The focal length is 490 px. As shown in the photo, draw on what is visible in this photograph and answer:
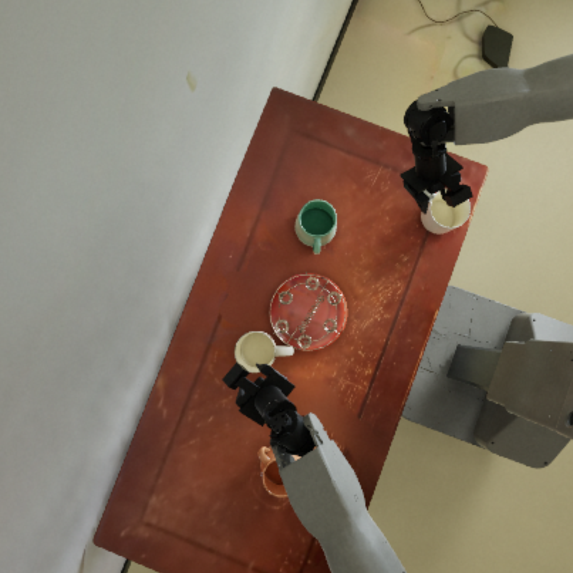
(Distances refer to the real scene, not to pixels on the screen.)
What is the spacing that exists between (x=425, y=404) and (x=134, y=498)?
1012mm

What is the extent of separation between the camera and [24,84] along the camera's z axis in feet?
1.281

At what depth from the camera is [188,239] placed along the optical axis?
100.0cm

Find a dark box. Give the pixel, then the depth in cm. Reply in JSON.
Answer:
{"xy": [492, 37], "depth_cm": 202.0}

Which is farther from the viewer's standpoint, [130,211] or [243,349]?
[243,349]

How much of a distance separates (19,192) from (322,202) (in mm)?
737

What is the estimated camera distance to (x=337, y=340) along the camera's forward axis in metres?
1.159

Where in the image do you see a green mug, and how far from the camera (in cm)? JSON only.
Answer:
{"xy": [319, 228], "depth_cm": 117.3}

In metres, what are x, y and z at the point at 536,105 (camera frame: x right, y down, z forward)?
(0.414, -0.297, 0.807)

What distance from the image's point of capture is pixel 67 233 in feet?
1.762

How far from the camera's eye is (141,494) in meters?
1.138

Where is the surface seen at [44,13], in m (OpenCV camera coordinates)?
(-0.186, -0.210, 0.383)

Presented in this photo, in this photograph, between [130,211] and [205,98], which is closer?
[130,211]

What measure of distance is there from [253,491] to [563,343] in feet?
2.489

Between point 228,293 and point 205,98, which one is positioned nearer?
point 205,98

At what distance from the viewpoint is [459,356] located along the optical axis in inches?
64.78

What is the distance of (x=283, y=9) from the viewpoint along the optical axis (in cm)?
103.5

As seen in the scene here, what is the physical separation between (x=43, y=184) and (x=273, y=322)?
0.743m

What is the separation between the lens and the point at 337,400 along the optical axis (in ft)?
3.768
